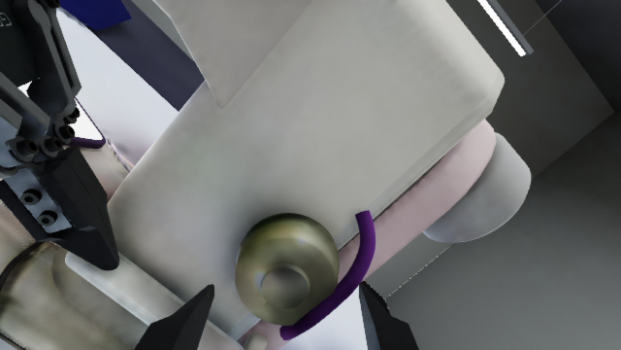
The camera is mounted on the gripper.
Seen from the camera, which is farther off, the spot at pixel x=92, y=129 or the spot at pixel x=171, y=236?
Answer:
the spot at pixel x=92, y=129
Seen from the camera, which is farther off, the spot at pixel x=304, y=298 or the spot at pixel x=494, y=221?
Answer:
the spot at pixel x=494, y=221
Looking at this photo, what's the depth of the spot at pixel x=110, y=303?
Answer:
approx. 173 millimeters
depth from camera for the spot at pixel x=409, y=229
Answer:
approx. 169 millimeters
Depth reading at the spot at pixel x=152, y=260?
Answer:
approx. 166 millimeters
Judging from the image, how far is the spot at pixel x=171, y=236 from the spot at pixel x=409, y=229?
Answer:
approx. 132 millimeters
